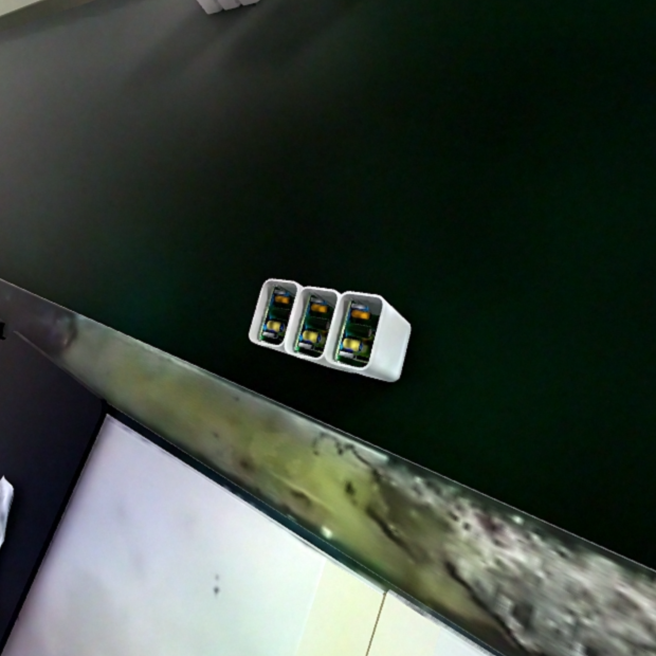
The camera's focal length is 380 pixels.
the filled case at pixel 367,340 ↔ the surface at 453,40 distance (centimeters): 21
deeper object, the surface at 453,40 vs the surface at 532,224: surface at 453,40
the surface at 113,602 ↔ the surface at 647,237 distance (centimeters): 36
